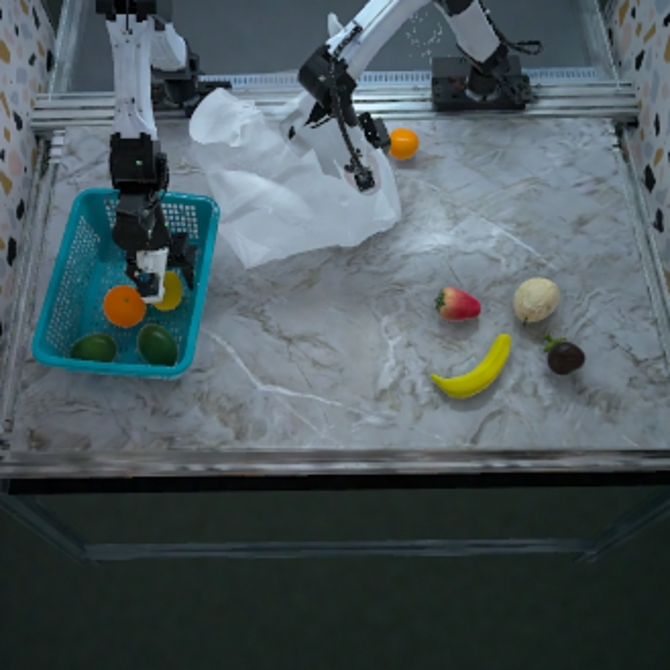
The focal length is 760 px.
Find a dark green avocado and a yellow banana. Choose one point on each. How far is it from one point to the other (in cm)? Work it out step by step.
Dark green avocado: pixel (168, 353), depth ~ 127.0 cm
Yellow banana: pixel (465, 387), depth ~ 125.4 cm
Offset in the image plane ~ 49.4 cm
Depth offset = 127.0 - 125.4 = 1.6 cm
Distance = sqrt(offset in the image plane**2 + depth offset**2) = sqrt(49.4**2 + 1.6**2) = 49.4 cm
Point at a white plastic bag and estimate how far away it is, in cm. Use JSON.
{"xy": [302, 192], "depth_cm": 130.7}
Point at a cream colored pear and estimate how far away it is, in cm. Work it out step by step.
Pixel: (542, 292)
Opposite edges: (515, 309), (557, 288)
Size in the image = sqrt((557 - 515)**2 + (309 - 288)**2) = 47 px
Real size ~ 7.9 cm
Distance from the camera = focal length * real size / size in the image = 760 * 7.9 / 47 = 127.7 cm
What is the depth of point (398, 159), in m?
1.509
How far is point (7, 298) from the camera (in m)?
1.438
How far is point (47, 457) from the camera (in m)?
1.259
